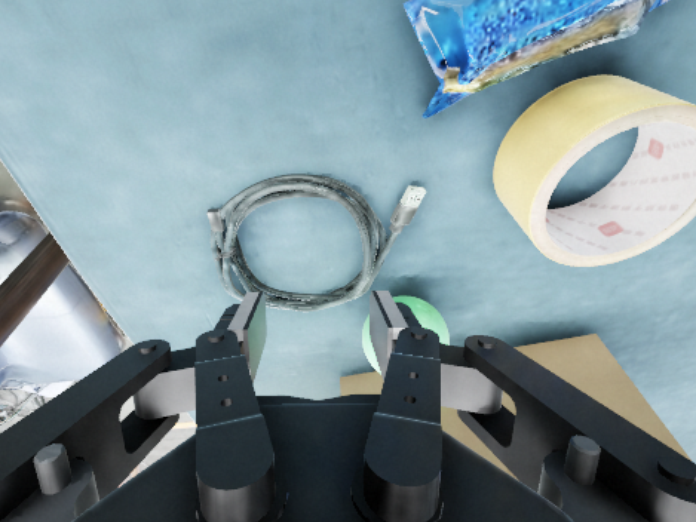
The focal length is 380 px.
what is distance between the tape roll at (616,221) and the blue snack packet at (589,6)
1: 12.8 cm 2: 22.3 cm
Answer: 1
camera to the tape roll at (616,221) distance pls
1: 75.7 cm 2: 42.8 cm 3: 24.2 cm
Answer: 3
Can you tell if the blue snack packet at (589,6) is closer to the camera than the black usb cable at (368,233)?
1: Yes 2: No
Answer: 1
